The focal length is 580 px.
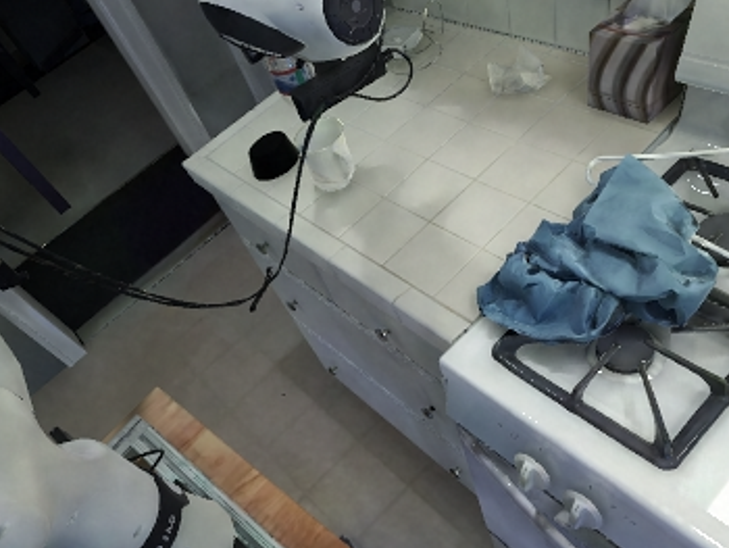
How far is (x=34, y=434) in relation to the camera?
43.4 cm

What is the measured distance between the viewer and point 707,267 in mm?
683

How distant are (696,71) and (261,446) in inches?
60.49

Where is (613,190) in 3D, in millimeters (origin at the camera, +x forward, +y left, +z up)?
(768, -325, 104)

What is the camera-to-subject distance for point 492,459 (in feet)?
2.737

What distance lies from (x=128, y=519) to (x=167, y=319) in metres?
1.932

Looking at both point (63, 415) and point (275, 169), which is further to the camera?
point (63, 415)

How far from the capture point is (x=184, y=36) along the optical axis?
2190 mm

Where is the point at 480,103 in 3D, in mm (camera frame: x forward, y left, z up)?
(1121, -215, 306)

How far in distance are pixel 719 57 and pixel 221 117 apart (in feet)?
6.306

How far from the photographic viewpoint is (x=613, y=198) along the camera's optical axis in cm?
75.9

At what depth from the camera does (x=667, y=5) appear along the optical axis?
86.7cm

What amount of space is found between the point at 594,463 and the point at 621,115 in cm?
61.1

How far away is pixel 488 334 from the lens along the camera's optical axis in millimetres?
785

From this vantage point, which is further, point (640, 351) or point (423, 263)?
point (423, 263)

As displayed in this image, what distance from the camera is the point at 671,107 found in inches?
37.90

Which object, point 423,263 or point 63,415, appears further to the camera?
point 63,415
